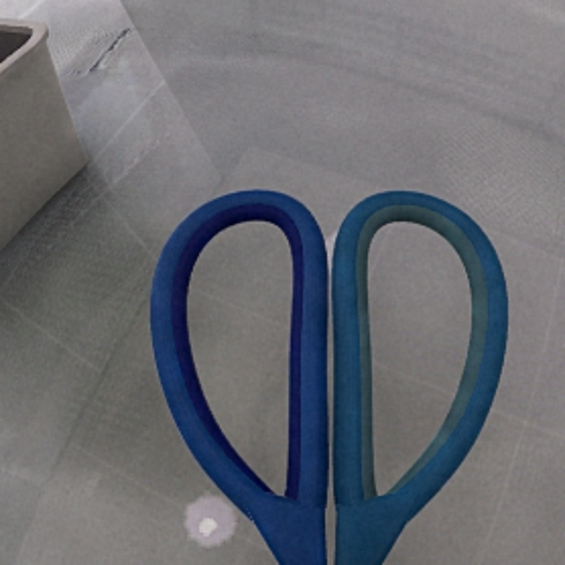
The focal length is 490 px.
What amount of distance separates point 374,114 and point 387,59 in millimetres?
45

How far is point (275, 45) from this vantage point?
0.24 meters

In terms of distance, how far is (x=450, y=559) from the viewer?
12.2cm

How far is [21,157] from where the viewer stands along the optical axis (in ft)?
0.55

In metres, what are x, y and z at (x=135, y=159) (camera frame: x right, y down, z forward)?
(-0.065, -0.055, 0.204)

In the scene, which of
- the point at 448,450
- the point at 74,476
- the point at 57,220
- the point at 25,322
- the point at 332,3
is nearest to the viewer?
the point at 448,450

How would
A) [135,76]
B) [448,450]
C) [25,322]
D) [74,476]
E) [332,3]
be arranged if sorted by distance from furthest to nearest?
[332,3], [135,76], [25,322], [74,476], [448,450]

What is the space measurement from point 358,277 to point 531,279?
108 millimetres

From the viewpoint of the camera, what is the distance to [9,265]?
18.4 cm

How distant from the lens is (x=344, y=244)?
9.1cm

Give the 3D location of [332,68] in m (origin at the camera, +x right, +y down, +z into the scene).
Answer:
(0.023, -0.107, 0.225)

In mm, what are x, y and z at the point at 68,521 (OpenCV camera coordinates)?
(-72, 76, 135)

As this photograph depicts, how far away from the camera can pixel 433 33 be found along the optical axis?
23.8 centimetres

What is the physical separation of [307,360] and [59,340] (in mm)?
122

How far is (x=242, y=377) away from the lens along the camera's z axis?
15.5 cm

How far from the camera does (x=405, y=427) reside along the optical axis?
143mm

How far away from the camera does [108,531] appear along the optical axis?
0.437ft

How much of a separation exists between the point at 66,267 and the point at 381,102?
15.4 cm

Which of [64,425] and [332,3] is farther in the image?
[332,3]

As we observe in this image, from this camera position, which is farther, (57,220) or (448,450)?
(57,220)

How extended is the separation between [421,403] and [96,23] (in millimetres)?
292

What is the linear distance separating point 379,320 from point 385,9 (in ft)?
0.65
